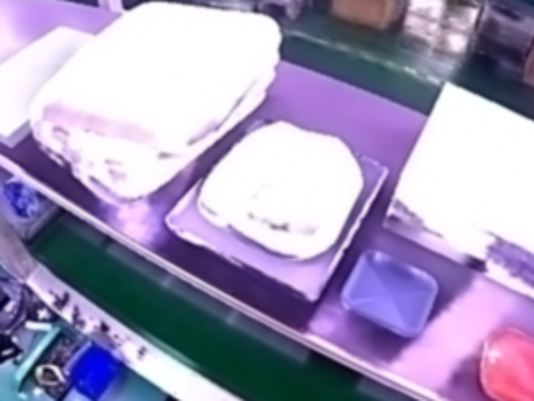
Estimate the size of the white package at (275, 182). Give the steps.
Real size ≈ 16.6 cm
Opposite edges: (224, 157), (347, 219)
Size in pixels = √((347 − 224)² + (219 − 157)²) = 138 px
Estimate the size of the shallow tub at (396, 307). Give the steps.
Real size ≈ 9.9 cm
Opposite edges: (350, 276), (429, 313)
Size in pixels = √((429 − 350)² + (313 − 276)²) = 87 px
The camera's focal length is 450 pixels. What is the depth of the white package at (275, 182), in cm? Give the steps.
Distance from the camera = focal length × real size ÷ size in pixels = 450 × 16.6 ÷ 138 = 54.1 cm
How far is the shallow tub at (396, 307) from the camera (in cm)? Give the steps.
Distance from the camera = focal length × real size ÷ size in pixels = 450 × 9.9 ÷ 87 = 51.2 cm
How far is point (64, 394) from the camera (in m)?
0.84
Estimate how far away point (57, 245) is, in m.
1.11
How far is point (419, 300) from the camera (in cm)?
49.5
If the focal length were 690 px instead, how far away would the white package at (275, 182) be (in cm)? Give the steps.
Distance from the camera = focal length × real size ÷ size in pixels = 690 × 16.6 ÷ 138 = 83.0 cm
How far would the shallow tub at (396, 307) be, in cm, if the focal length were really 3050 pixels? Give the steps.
Distance from the camera = focal length × real size ÷ size in pixels = 3050 × 9.9 ÷ 87 = 347.1 cm
